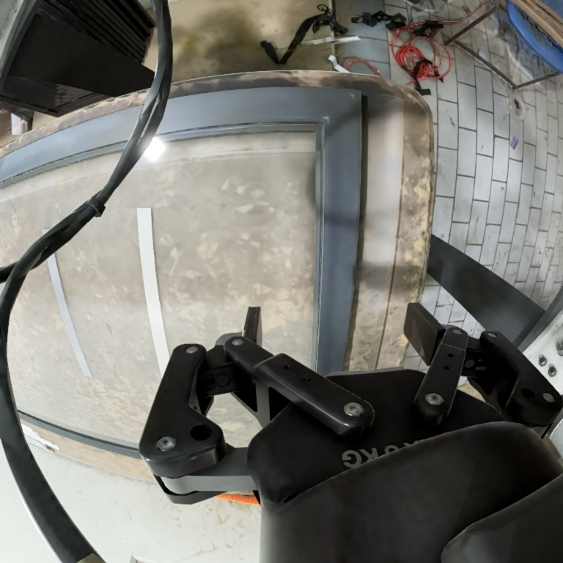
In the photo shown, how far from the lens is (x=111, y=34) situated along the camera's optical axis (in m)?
0.553

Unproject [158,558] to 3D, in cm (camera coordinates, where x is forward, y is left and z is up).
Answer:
(36.7, 27.9, -62.8)

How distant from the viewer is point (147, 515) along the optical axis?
46.8cm

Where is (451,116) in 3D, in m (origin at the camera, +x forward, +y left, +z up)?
(0.913, -0.738, 0.719)

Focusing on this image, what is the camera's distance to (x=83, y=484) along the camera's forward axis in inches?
19.75

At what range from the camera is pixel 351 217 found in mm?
265

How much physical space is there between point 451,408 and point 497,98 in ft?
5.035

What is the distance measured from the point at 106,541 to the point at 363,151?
922mm

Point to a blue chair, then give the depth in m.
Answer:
(456,37), 0.679 m

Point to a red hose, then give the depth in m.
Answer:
(411, 40), 0.771 m

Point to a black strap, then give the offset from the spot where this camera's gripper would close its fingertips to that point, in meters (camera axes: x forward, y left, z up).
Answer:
(268, 48), offset (0.628, 0.080, 0.893)

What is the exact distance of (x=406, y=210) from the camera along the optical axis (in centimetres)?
27.7

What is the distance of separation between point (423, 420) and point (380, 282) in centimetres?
26.1

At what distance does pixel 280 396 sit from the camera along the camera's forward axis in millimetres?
94

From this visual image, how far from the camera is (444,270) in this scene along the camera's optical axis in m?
0.709

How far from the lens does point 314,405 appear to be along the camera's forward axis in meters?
0.072

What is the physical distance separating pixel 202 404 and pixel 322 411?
5.8cm

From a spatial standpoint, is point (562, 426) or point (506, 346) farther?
point (562, 426)

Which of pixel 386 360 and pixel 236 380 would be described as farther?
pixel 386 360

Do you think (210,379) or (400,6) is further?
(400,6)
